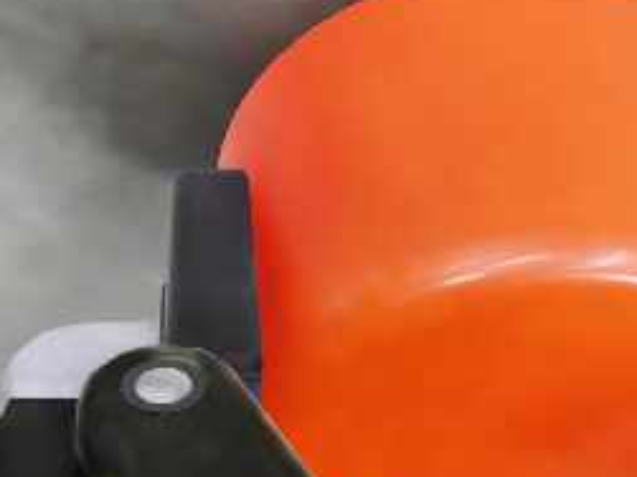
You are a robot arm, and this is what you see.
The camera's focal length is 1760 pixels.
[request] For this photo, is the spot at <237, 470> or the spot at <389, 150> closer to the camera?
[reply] the spot at <237, 470>
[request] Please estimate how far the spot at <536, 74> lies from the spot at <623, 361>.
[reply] 2.5 cm
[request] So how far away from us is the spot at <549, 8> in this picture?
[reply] 15.3 cm
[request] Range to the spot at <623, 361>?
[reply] 14.1 cm
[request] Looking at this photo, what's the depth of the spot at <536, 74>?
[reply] 14.7 cm
